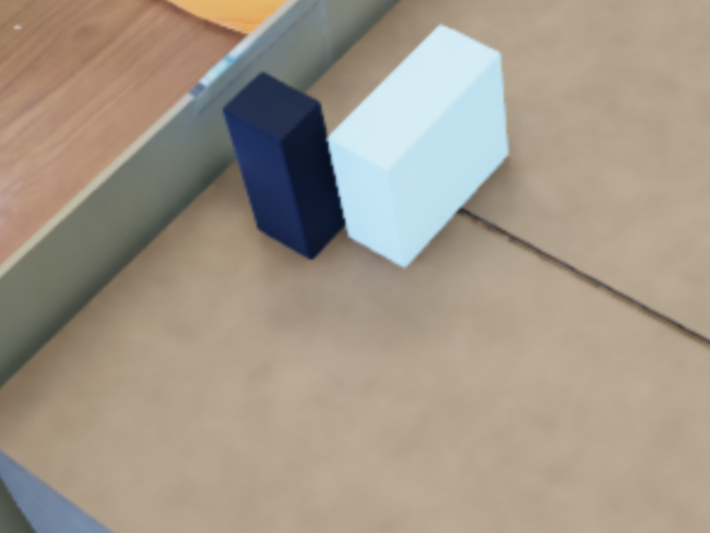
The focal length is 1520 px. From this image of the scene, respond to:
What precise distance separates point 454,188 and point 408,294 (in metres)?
0.063

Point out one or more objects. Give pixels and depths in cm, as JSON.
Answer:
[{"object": "pale blue box", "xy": [449, 128], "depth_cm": 77.8}, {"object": "dark case", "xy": [272, 150], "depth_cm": 75.7}]

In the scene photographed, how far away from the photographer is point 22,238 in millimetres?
984

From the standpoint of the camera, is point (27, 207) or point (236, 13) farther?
point (236, 13)

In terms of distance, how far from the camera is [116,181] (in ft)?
2.616

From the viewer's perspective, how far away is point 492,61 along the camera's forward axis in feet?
2.568

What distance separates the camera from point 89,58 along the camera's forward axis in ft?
3.527

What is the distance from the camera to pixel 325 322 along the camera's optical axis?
797mm

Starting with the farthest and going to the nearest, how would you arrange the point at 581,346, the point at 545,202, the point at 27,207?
1. the point at 27,207
2. the point at 545,202
3. the point at 581,346

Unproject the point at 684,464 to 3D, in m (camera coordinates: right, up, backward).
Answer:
(0.157, -0.095, -0.719)

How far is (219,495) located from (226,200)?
0.608 ft

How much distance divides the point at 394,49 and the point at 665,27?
6.34 inches

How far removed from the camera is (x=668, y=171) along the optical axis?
0.827 m

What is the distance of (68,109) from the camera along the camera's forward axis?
104.8cm

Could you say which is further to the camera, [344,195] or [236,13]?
[236,13]

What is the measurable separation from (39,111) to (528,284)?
41.4cm

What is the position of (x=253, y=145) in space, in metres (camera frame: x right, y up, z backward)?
(-0.051, 0.061, -0.768)

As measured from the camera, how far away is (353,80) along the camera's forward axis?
898 millimetres
